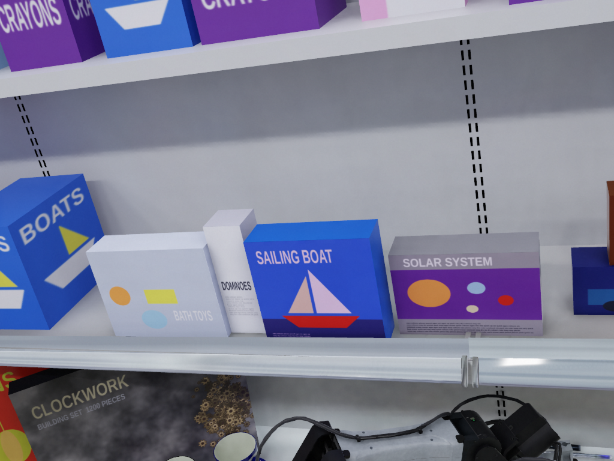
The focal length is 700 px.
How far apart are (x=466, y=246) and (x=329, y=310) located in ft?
0.74

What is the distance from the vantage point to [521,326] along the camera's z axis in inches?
40.20

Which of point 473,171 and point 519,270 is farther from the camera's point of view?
point 473,171

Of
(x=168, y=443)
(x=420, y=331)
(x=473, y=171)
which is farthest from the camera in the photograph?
(x=168, y=443)

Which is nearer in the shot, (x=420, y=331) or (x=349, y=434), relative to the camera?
(x=349, y=434)

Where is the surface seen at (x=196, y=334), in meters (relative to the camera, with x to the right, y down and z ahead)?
(-0.188, 0.177, 1.187)

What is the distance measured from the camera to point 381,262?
104.2 centimetres

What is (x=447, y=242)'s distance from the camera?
1.03 metres

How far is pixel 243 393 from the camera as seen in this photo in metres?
1.51

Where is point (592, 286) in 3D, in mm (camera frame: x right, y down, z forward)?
(417, 82, 1020)

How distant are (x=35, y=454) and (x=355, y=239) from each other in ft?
2.79

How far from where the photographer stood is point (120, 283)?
1.18 m

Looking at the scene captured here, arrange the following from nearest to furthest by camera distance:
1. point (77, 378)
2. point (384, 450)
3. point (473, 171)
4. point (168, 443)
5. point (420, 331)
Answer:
point (384, 450), point (420, 331), point (473, 171), point (77, 378), point (168, 443)

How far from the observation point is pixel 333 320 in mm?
1066

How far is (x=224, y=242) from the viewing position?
1099 mm

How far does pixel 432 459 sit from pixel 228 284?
0.41m

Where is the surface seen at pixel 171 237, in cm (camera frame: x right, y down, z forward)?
(-22.4, 1.1, 116.0)

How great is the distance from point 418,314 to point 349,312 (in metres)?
0.11

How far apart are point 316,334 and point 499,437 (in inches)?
12.43

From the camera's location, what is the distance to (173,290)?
3.792 feet

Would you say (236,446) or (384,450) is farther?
(236,446)

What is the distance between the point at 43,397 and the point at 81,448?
0.485ft

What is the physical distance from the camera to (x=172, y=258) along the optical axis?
44.29 inches
